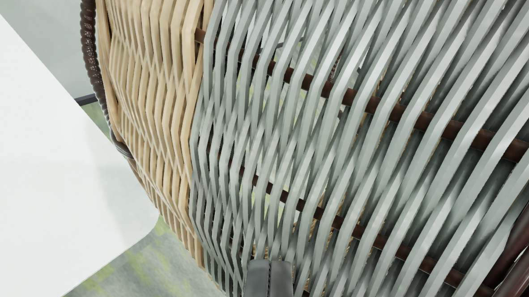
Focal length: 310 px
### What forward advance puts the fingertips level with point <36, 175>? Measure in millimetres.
Roughly 208 millimetres.

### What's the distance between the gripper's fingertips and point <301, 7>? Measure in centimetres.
I'd put it at 8.9 centimetres.

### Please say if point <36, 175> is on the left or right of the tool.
Left for point <36, 175>.

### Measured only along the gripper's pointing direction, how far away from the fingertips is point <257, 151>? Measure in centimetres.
Roughly 1.9 centimetres.

